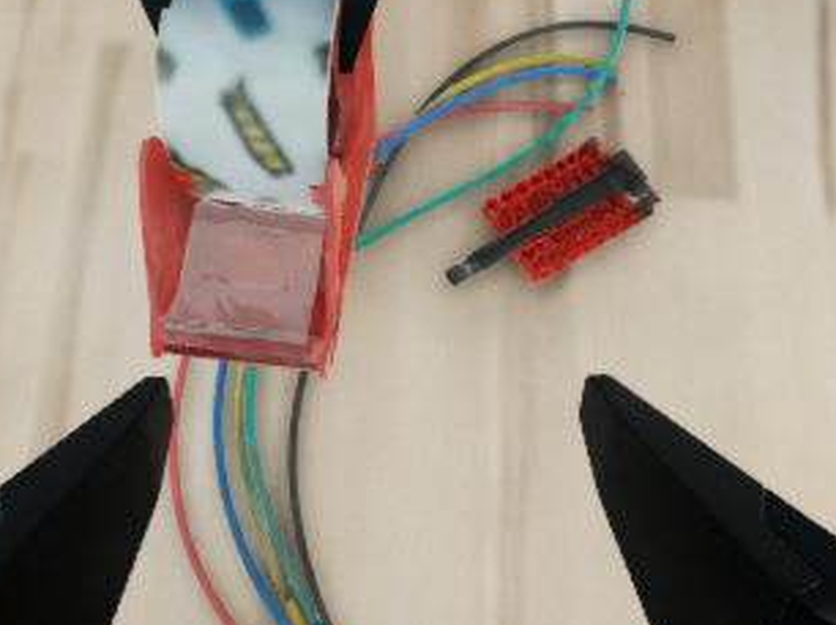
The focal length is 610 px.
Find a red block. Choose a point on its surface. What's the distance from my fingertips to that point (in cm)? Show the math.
Where the fingertips would meet: at (376, 409), depth ≈ 11.8 cm
Red block: at (555, 241), depth ≈ 29.8 cm
Ahead = object depth - fingertip depth = 29.8 - 11.8 = 18.0 cm
Right of the fingertips ≈ 9.1 cm
Down from the fingertips ≈ -3.4 cm
Straight-line distance = √(ahead² + right² + down²) = √(18.0² + 9.1² + (-3.4)²) = 20.5 cm
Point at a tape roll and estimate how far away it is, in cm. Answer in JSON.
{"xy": [249, 47], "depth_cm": 17.1}
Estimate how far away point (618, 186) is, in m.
0.296
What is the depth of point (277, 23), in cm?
17.1
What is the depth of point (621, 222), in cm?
30.2
